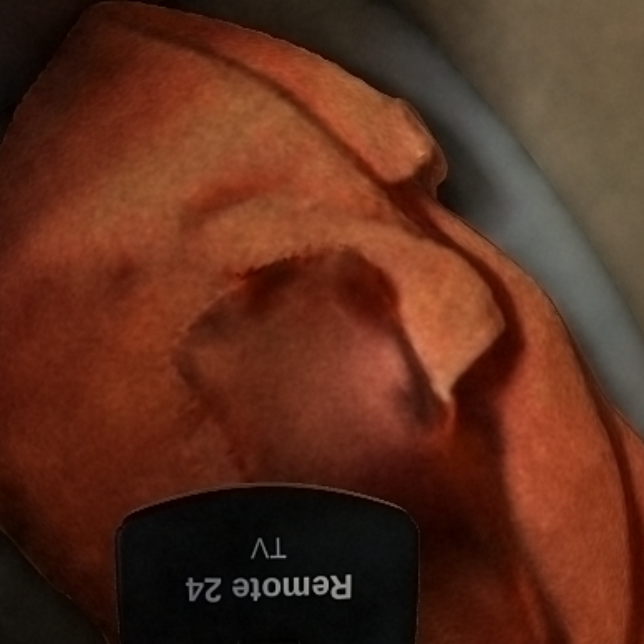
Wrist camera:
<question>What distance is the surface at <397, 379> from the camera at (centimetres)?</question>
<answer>~12.7 cm</answer>
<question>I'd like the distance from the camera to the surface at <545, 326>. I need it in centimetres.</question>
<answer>~13.3 cm</answer>
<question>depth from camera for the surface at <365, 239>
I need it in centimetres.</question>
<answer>~12.3 cm</answer>
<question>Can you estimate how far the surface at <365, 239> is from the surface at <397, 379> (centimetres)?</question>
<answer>~3.4 cm</answer>
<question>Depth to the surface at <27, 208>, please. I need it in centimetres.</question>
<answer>~12.2 cm</answer>
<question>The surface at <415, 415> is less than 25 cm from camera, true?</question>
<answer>Yes</answer>
